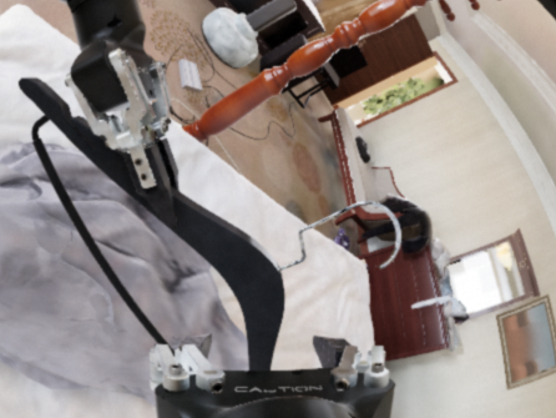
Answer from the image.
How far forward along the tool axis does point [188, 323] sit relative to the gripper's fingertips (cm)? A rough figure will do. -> 29
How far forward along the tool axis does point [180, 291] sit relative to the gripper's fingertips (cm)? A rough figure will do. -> 31
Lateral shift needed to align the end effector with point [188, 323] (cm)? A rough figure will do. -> 11 to the left
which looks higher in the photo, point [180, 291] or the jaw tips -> point [180, 291]
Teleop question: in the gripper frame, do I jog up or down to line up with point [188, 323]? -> down
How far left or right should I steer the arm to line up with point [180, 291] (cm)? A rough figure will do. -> 13 to the left
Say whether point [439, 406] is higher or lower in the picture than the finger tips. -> lower
